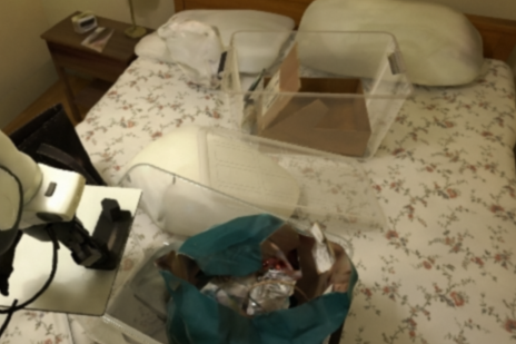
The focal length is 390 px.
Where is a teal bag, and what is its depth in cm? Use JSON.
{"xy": [270, 312], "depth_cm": 66.8}
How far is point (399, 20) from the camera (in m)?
1.48
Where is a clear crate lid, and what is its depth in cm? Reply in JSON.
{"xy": [293, 178], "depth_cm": 109.9}
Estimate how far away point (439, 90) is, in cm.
148.1
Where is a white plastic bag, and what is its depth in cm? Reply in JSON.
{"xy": [200, 52], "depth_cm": 140.1}
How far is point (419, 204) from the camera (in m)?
1.13
